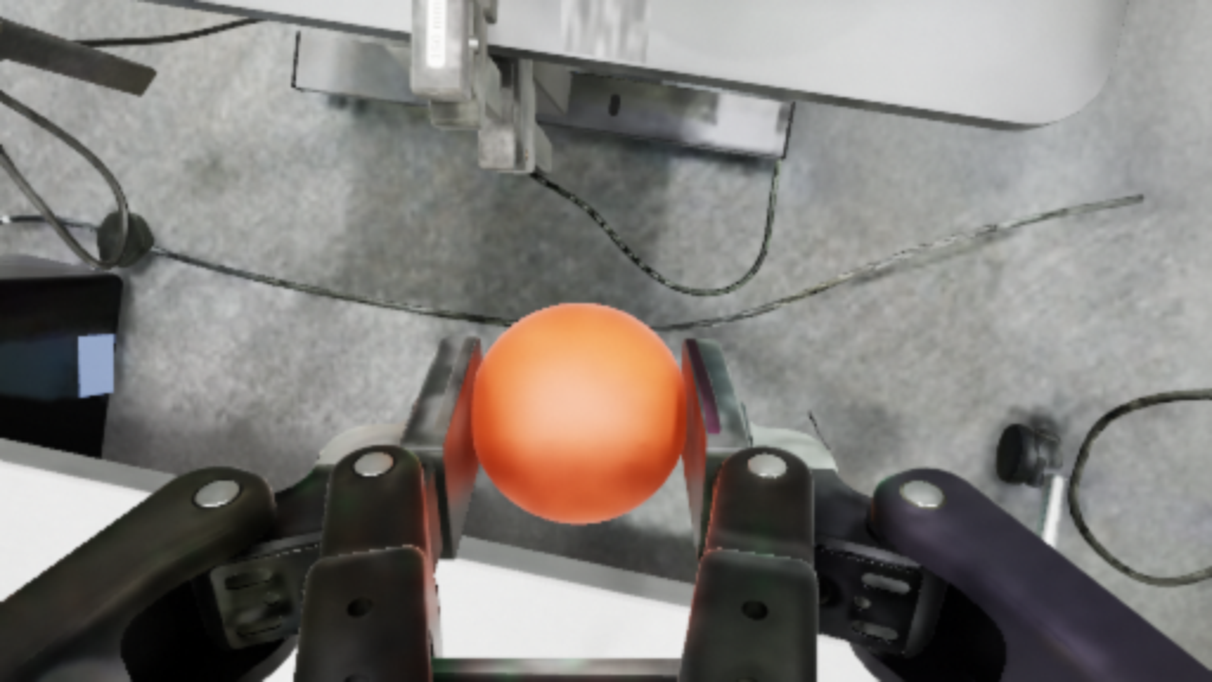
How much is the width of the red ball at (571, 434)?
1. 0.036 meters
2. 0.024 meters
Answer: 1. 0.036 meters
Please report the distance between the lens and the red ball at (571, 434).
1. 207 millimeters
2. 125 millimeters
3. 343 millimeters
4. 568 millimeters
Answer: 2. 125 millimeters
